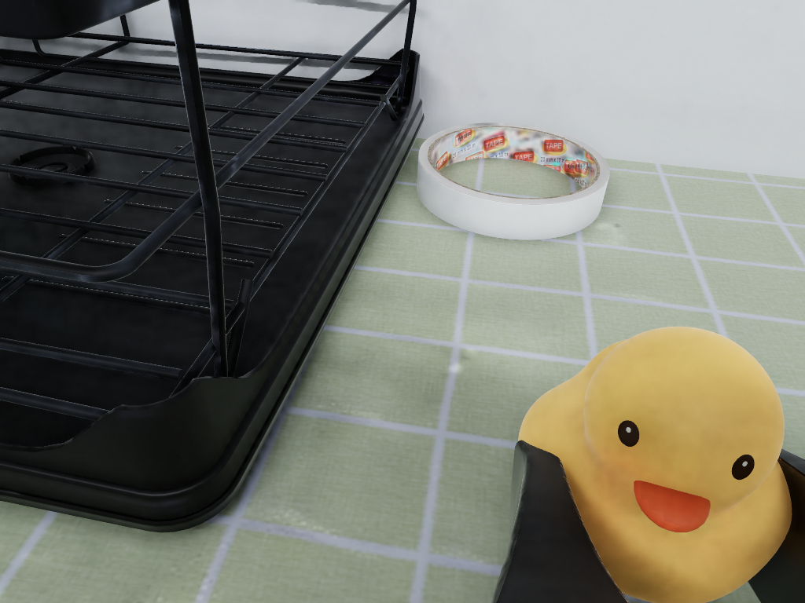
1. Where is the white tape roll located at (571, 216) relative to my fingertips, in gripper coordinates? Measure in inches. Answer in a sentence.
Move the gripper 1.2 inches right, 0.9 inches up and 6.3 inches forward.
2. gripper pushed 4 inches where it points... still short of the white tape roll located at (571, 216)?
yes
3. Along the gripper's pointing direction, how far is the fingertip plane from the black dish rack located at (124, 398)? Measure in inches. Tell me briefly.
Approximately 2.1 inches.
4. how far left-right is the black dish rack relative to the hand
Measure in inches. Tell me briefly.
Something like 4.8 inches left.
